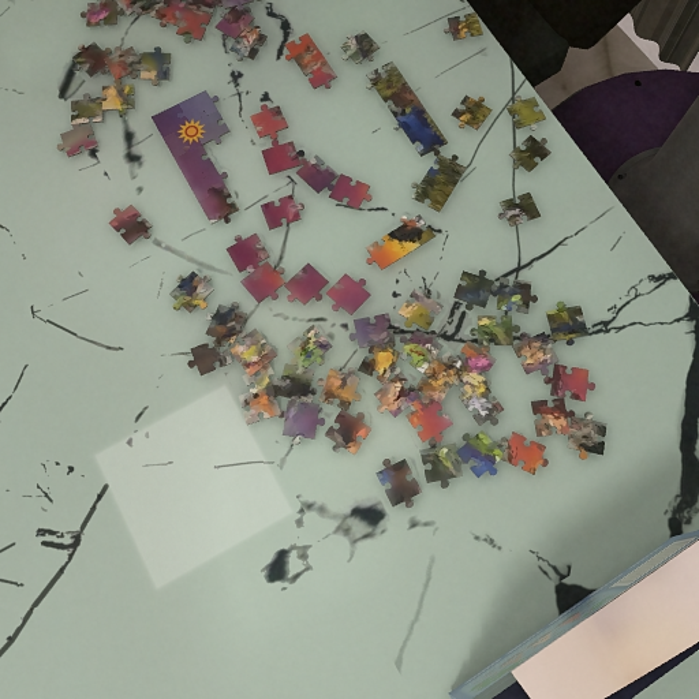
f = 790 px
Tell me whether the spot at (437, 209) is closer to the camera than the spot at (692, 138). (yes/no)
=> Yes.
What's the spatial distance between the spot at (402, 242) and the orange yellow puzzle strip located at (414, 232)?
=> 16 millimetres.
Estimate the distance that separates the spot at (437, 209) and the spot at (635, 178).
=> 596 millimetres.
